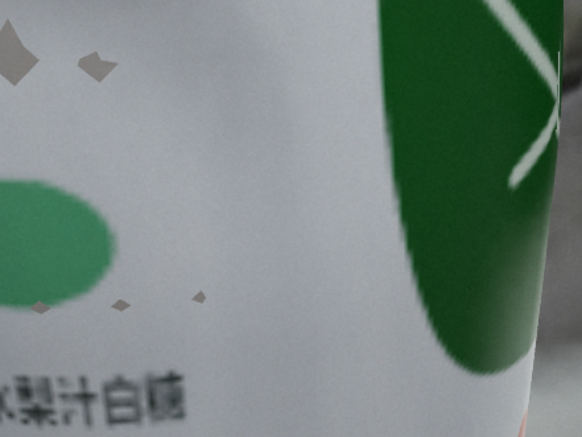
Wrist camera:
<question>Estimate the distance between the camera and the spot at (524,396). Measure in millimeters.</question>
<answer>68</answer>
<question>Give the depth of the spot at (544,423) relative to the camera. Measure in millimeters.</question>
<answer>263</answer>
<question>Give me the depth of the spot at (536,271). Measure in millimeters.</question>
<answer>63</answer>
<question>What's the depth to the spot at (153,395), in millimeters?</question>
<answer>53</answer>
<question>How far into the scene is the spot at (580,141), counting from the camera, in millimeters?</question>
<answer>406</answer>
